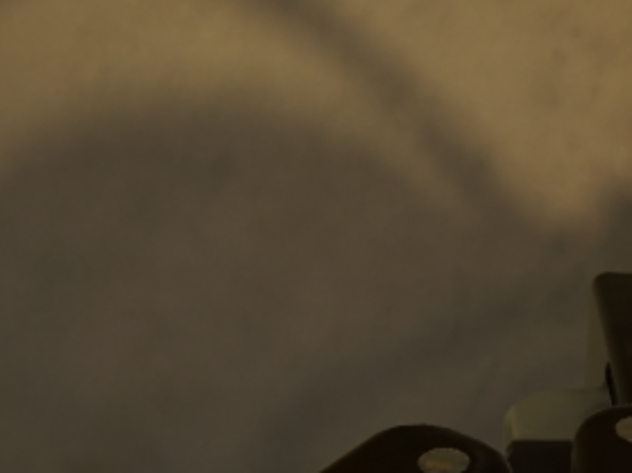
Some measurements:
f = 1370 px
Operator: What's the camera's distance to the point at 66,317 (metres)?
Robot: 0.246
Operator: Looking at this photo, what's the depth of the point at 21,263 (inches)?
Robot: 9.6
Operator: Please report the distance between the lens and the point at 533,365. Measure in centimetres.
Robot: 24.4
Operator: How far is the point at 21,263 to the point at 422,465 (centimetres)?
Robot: 13.9
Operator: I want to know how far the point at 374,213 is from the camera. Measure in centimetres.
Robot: 23.6
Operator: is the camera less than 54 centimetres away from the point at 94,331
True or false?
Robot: true
